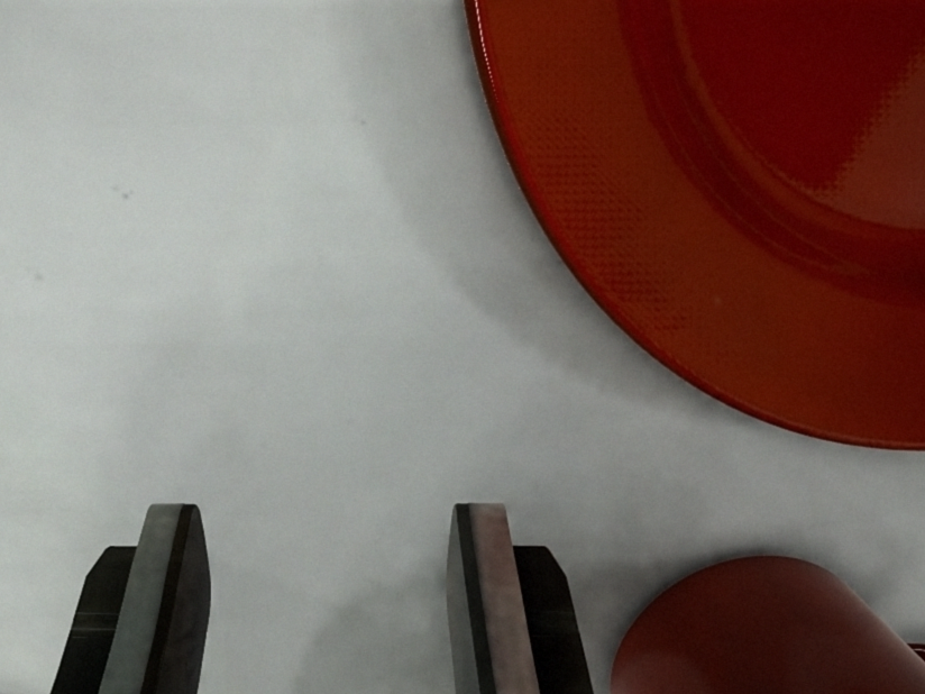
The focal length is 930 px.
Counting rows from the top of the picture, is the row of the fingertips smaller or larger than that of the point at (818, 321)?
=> larger
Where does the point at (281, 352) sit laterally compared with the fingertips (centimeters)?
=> 1.5cm left
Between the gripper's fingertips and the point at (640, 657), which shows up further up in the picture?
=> the gripper's fingertips
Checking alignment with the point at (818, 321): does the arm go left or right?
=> right
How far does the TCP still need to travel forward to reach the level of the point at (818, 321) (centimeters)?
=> about 9.6cm
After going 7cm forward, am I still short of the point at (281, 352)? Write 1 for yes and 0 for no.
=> 1
